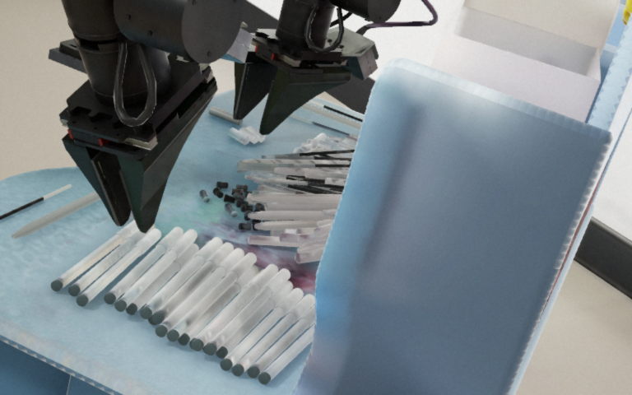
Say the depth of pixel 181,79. 739 mm.
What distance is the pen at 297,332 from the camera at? 811 mm.
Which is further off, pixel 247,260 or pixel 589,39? Pixel 247,260.
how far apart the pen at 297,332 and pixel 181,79 218 mm.
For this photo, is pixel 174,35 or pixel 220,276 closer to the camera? Pixel 174,35.
